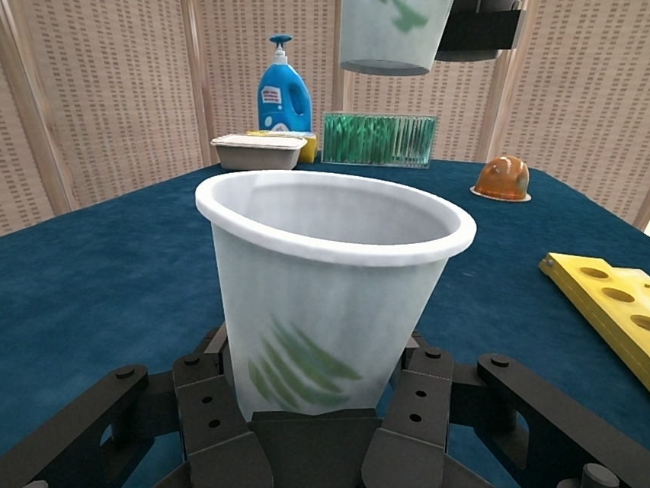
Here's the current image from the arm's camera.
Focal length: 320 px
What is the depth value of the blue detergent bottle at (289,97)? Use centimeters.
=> 78.7 centimetres.
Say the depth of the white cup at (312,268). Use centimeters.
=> 6.1 centimetres.
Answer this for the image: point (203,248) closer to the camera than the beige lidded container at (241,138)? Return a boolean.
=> True
